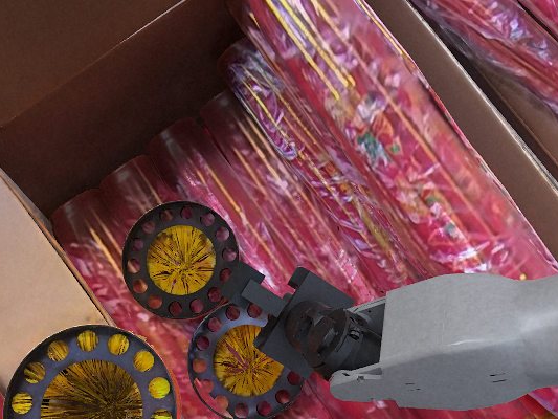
How do the spot at pixel (339, 8) and the black holed ring near (211, 338) compare, which is closer to the camera?
The spot at pixel (339, 8).

For my depth test, please say which of the spot at pixel (557, 298) and the spot at pixel (421, 126) is the farther object.
The spot at pixel (421, 126), I'd say.

Depth to the spot at pixel (342, 113), please.
95.8 centimetres.

How far is the black holed ring near (211, 338) to the spot at pixel (339, 8)?
About 47.8 centimetres.

As seen in the photo, which lies farther from the camera: the spot at pixel (439, 355) or the spot at pixel (371, 219)?
The spot at pixel (371, 219), it's more distant.

How much distance separates the camera from the spot at pixel (521, 110)?
Roughly 102.9 centimetres.

Give me the direct distance from the spot at pixel (342, 113) to the spot at pixel (371, 219).
Looks like 18.9 centimetres.

